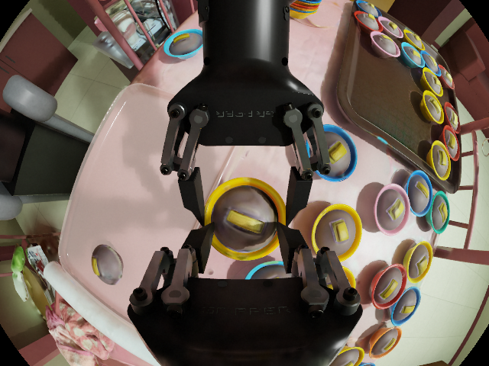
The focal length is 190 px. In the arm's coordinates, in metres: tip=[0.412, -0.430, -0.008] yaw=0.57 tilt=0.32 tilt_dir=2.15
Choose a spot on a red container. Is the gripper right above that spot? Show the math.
Red container: at (389, 284)
Spot straight below the gripper: (244, 222)
Offset right in the picture ≈ 0.212 m
Offset up in the picture ≈ -0.108 m
Picture right, in the arm's axes = (cos(yaw), sin(yaw)) = (cos(0.57), sin(0.57)) = (0.842, 0.540)
Picture up, in the arm's axes = (-sin(yaw), cos(yaw)) = (-0.540, 0.842)
Move = offset right × picture right + offset up × picture up = 0.212 × (0.842, 0.540) + (-0.108) × (-0.540, 0.842) = (0.237, 0.024) m
New position = tip + move = (0.412, -0.430) + (0.237, 0.024) = (0.649, -0.406) m
Distance to move = √(0.237² + 0.024²) = 0.238 m
Lined up (within 0.02 m)? 0.238 ≥ 0.02, so no
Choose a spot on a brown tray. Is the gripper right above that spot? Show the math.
Brown tray: at (370, 87)
Spot straight below the gripper: (244, 222)
Offset right in the picture ≈ 0.230 m
Offset up in the picture ≈ 0.222 m
Picture right, in the arm's axes = (cos(yaw), sin(yaw)) = (cos(0.57), sin(0.57)) = (0.842, 0.540)
Picture up, in the arm's axes = (-sin(yaw), cos(yaw)) = (-0.540, 0.842)
Move = offset right × picture right + offset up × picture up = 0.230 × (0.842, 0.540) + 0.222 × (-0.540, 0.842) = (0.074, 0.311) m
New position = tip + move = (0.412, -0.430) + (0.074, 0.311) = (0.486, -0.119) m
Distance to move = √(0.074² + 0.311²) = 0.320 m
Lined up (within 0.02 m)? 0.320 ≥ 0.02, so no
